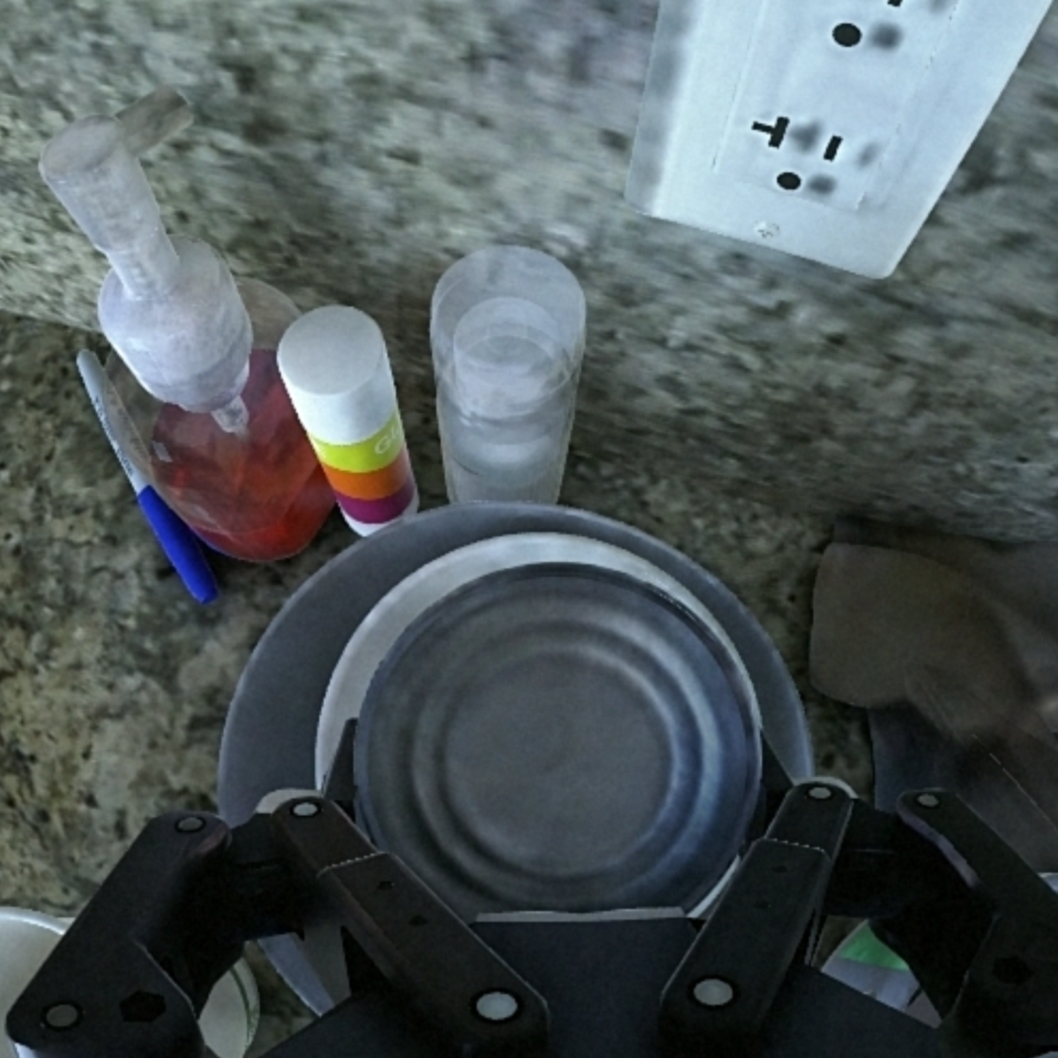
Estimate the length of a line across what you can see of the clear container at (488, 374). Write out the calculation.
Real span ≈ 3.9 cm
Edge pixels: (434, 374), (578, 374)
Span in the image = 578 − 434 = 144 px
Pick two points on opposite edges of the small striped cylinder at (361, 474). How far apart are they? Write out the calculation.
Real span ≈ 2.7 cm
Edge pixels: (330, 483), (408, 461)
Span in the image = √((408 − 330)² + (483 − 461)²) = 81 px
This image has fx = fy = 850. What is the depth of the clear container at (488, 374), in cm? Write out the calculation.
Distance = focal length × real span / span in the image = 850 × 3.9 / 144 = 23.0 cm
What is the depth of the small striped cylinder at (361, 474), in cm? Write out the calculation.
Distance = focal length × real span / span in the image = 850 × 2.7 / 81 = 28.3 cm
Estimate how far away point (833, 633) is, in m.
0.284
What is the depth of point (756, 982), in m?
0.082
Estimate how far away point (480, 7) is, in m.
0.155
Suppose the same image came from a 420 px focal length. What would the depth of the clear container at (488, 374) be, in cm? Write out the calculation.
Distance = focal length × real span / span in the image = 420 × 3.9 / 144 = 11.4 cm
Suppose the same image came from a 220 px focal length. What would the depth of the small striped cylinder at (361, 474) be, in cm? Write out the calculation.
Distance = focal length × real span / span in the image = 220 × 2.7 / 81 = 7.3 cm
